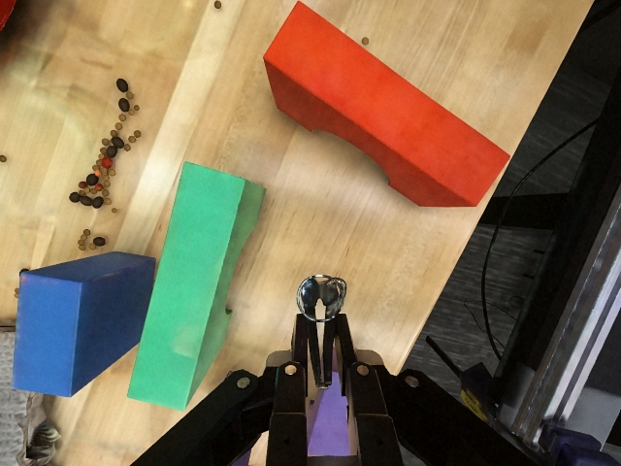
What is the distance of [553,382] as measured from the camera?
9.99 inches

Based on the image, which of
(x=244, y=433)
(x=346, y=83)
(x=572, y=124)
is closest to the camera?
(x=244, y=433)

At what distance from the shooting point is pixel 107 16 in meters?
0.202

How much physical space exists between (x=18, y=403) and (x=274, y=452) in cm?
27.9

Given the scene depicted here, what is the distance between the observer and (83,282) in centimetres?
15.0

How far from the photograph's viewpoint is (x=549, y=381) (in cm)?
25.7

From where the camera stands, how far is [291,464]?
6.8 centimetres

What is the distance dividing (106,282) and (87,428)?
0.184 meters

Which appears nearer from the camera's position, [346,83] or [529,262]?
[346,83]

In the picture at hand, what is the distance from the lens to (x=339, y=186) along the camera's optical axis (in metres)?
0.220

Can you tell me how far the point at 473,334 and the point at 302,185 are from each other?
1.433 metres

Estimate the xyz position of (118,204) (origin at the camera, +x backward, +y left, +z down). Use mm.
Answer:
(-217, 166, -25)

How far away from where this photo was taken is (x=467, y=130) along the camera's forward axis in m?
0.144

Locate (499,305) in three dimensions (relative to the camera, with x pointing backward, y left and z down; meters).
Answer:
(-1.244, -0.937, 0.359)

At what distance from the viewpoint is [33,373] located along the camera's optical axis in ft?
0.502

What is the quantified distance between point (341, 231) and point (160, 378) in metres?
0.166

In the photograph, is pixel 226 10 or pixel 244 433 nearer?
pixel 244 433
